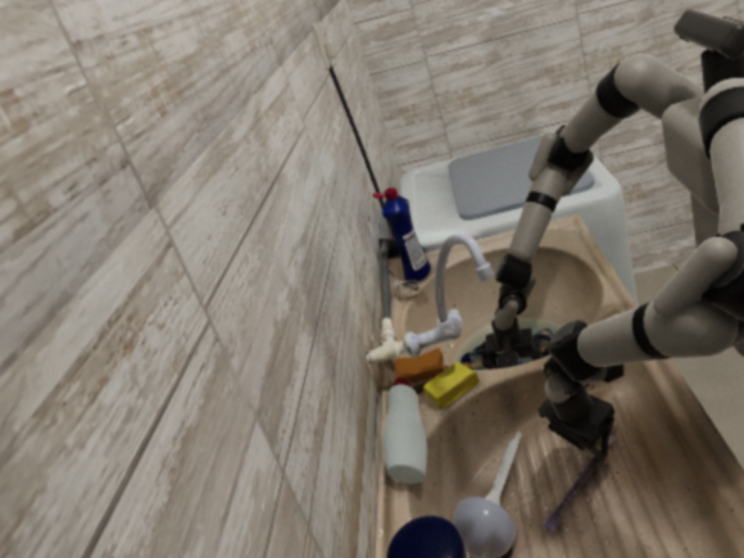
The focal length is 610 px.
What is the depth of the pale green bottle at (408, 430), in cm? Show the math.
Real span ≈ 6.9 cm
Edge pixels: (383, 430), (424, 430)
Span in pixels = 424 - 383 = 41 px
Depth = focal length * real span / span in pixels = 610 * 6.9 / 41 = 102.7 cm
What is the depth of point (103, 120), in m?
0.478
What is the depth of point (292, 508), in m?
0.631
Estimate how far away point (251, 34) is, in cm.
95.0
